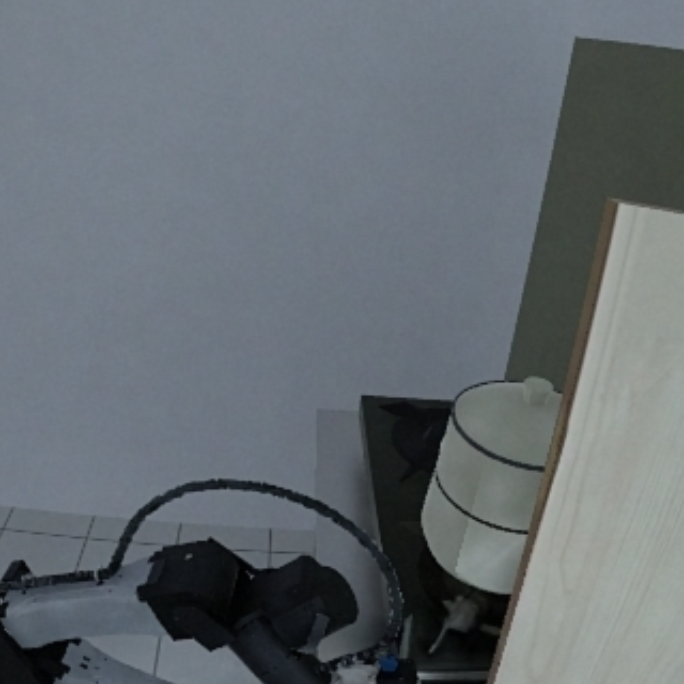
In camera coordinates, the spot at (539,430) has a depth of 861 millimetres.
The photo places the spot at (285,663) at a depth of 594 millimetres.
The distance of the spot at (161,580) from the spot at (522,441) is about 478 millimetres.
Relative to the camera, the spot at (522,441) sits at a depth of 852 millimetres.
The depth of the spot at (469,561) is 897 millimetres.
